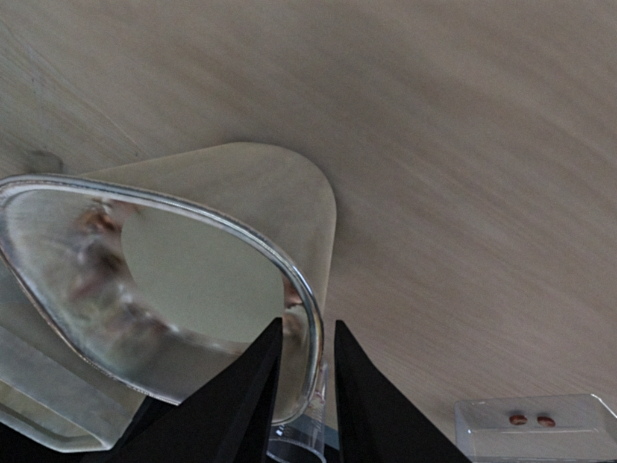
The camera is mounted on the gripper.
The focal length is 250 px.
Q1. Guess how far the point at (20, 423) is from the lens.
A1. 0.227 metres

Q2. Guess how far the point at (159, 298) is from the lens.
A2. 0.159 metres

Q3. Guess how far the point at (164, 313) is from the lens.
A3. 0.166 metres

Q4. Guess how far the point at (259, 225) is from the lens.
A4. 0.083 metres

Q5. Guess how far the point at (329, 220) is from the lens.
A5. 0.155 metres

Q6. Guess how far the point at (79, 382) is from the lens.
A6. 0.161 metres

